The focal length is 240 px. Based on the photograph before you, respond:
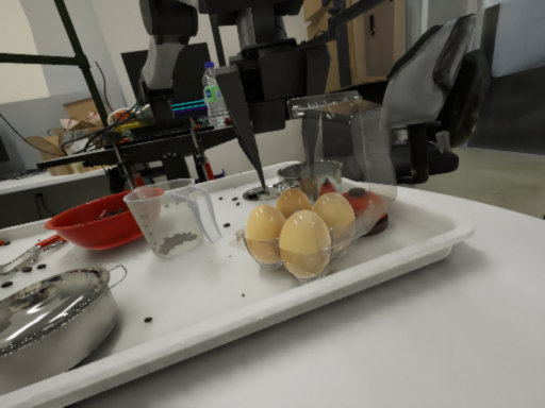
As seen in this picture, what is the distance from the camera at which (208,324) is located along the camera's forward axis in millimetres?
159

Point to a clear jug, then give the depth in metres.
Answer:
(172, 214), 0.275 metres

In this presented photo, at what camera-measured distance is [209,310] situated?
207mm

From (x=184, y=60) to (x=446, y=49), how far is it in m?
1.197

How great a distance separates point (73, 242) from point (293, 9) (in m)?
0.399

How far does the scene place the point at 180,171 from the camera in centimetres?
77.6

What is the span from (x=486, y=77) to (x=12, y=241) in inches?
66.95

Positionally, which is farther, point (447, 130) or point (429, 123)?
point (447, 130)

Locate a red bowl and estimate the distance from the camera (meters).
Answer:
[105, 231], 0.324 meters

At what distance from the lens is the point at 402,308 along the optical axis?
0.183 m

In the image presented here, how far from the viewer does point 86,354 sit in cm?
18.0

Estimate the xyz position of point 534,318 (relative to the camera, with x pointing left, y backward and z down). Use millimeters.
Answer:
(-173, -158, 75)

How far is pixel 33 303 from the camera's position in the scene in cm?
18.0

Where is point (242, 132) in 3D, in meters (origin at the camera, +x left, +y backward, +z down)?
(0.030, -0.239, -0.071)

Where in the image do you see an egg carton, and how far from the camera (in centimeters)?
(341, 141), 14.0 centimeters

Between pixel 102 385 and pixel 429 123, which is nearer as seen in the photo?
pixel 102 385

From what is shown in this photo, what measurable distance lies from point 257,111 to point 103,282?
0.715ft

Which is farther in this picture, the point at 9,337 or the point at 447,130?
the point at 447,130

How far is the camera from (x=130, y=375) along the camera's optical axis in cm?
15.9

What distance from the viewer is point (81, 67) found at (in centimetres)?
96.2
